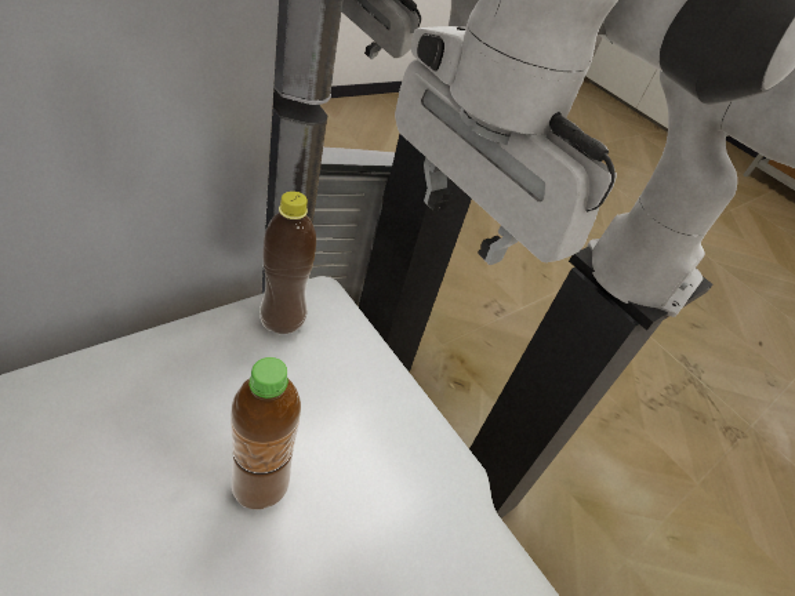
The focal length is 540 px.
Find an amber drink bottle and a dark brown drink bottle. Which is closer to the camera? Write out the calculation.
Amber drink bottle: at (260, 471), depth ≈ 51.9 cm
Dark brown drink bottle: at (297, 251), depth ≈ 65.4 cm
Compare the depths: 51.9 < 65.4
Closer to the camera: amber drink bottle
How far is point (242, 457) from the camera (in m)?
0.509
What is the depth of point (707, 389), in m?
1.970
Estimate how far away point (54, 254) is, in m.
0.591
